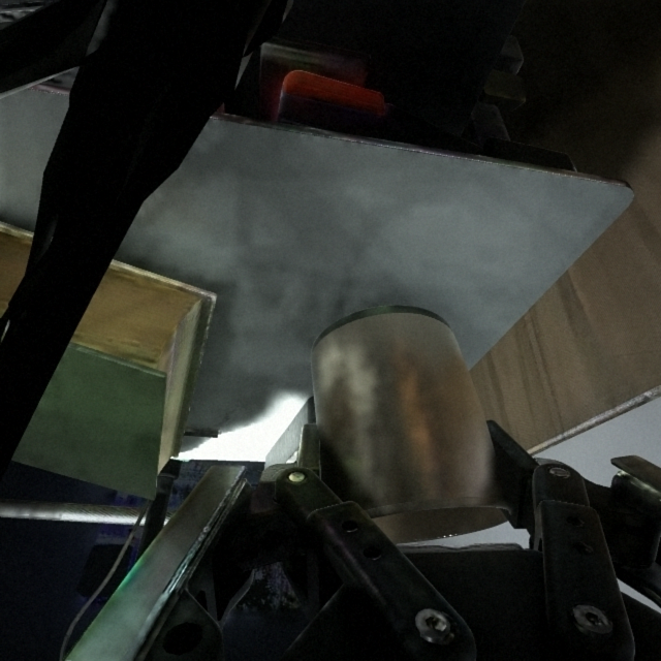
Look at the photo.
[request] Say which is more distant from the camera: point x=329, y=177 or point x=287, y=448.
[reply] point x=287, y=448
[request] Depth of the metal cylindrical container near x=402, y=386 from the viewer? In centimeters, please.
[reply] 13.5
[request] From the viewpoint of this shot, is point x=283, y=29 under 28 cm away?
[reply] Yes.
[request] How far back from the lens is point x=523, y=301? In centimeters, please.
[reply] 17.8
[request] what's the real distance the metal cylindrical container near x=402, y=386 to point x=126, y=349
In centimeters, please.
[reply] 8.5
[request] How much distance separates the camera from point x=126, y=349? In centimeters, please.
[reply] 12.7
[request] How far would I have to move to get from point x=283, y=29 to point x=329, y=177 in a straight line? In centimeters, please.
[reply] 6.3
